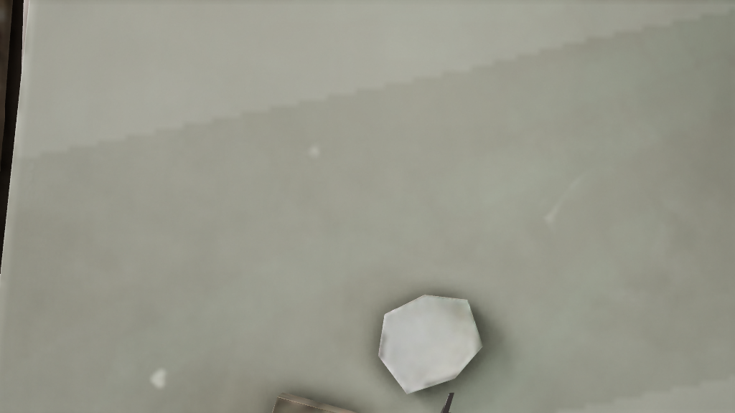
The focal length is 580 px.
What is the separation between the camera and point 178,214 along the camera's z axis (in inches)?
5.92

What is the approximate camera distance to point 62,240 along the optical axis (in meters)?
0.15

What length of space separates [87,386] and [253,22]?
0.338 ft

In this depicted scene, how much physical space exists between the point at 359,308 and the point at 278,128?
51 millimetres

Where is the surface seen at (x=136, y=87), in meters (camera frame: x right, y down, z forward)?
(-0.062, -0.032, 0.157)

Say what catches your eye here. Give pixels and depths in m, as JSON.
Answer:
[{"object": "pale chip", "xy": [425, 341], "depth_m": 0.136}]

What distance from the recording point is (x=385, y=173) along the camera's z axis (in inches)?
5.90

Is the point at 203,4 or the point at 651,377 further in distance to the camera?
the point at 203,4

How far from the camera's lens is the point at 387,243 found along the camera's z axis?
147mm

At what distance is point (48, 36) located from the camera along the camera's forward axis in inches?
6.30

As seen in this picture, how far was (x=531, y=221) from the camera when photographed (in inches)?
5.76

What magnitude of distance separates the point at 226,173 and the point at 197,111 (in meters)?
0.02

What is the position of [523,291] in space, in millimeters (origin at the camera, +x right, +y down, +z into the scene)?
(38, 21, 144)

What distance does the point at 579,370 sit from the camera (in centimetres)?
14.0

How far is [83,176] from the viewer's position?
6.03 inches
